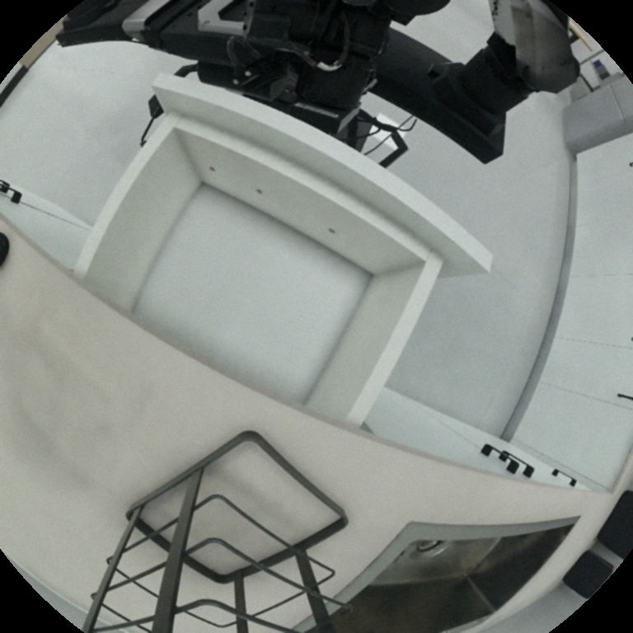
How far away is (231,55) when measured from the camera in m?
0.166

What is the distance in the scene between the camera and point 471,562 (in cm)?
48.3

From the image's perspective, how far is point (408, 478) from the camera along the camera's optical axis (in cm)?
18.9

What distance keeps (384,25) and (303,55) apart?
79 millimetres

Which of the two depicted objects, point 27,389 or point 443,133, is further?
point 443,133

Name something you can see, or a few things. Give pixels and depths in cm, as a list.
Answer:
- dark gray rack (175, 555): 7.3 cm

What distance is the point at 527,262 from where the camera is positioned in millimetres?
1164

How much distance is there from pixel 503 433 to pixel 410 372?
81.7 centimetres

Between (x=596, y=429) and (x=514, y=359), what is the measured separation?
24.01 inches

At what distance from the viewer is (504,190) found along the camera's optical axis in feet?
3.665

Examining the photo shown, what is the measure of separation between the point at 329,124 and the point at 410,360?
1.000 m

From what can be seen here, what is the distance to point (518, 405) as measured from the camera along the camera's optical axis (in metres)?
1.195

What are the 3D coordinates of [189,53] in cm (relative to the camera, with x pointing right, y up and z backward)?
(-18.4, 37.9, -22.6)

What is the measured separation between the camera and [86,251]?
18.9 cm

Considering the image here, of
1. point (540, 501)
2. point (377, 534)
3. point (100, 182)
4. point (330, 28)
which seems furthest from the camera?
point (100, 182)

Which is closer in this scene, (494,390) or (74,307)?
(74,307)

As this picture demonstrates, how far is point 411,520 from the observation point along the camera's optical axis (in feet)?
0.639

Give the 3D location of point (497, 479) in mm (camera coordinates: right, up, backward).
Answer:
(199, -179, -213)
